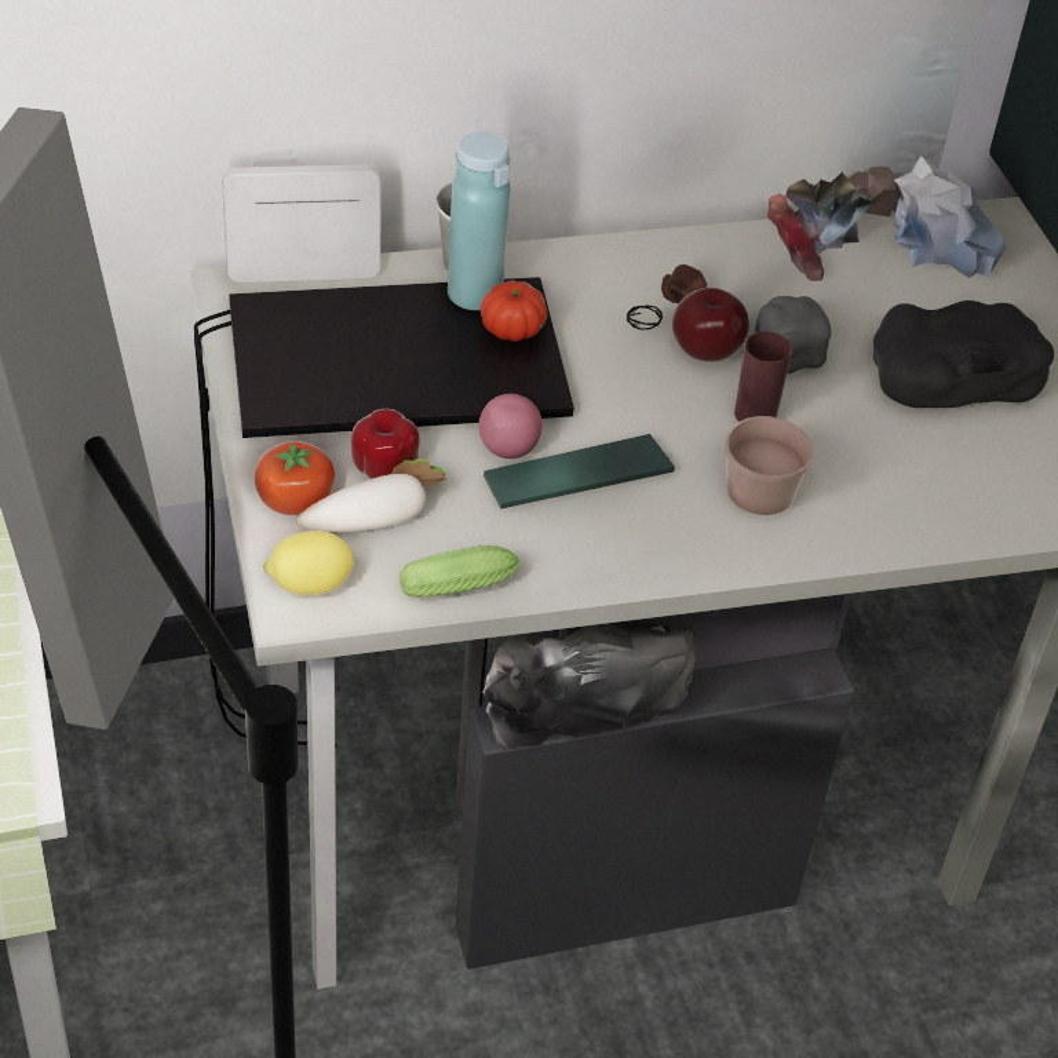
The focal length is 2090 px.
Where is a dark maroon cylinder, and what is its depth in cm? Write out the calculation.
Location: (769, 367)
Edges: (740, 374), (785, 381)
Apparent size = sqrt((785 - 740)^2 + (381 - 374)^2) = 46 px
Real size: about 4.9 cm
Distance from the camera = focal length * real size / apparent size = 2090 * 4.9 / 46 = 222.6 cm
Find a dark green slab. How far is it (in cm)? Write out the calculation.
Location: (615, 467)
Edges: (492, 490), (663, 452)
Apparent size = sqrt((663 - 492)^2 + (490 - 452)^2) = 175 px
Real size: about 19.8 cm
Distance from the camera = focal length * real size / apparent size = 2090 * 19.8 / 175 = 236.5 cm
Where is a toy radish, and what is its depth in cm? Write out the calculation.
Location: (338, 510)
Edges: (363, 482), (384, 527)
Apparent size = sqrt((384 - 363)^2 + (527 - 482)^2) = 50 px
Real size: about 5.1 cm
Distance from the camera = focal length * real size / apparent size = 2090 * 5.1 / 50 = 213.2 cm
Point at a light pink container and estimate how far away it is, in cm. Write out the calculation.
Location: (777, 467)
Edges: (769, 416), (769, 514)
Apparent size = 514 - 416 = 98 px
Real size: about 10.7 cm
Distance from the camera = focal length * real size / apparent size = 2090 * 10.7 / 98 = 228.2 cm
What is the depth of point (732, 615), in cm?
240.3
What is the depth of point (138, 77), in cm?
230.6
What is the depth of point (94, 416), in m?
1.46
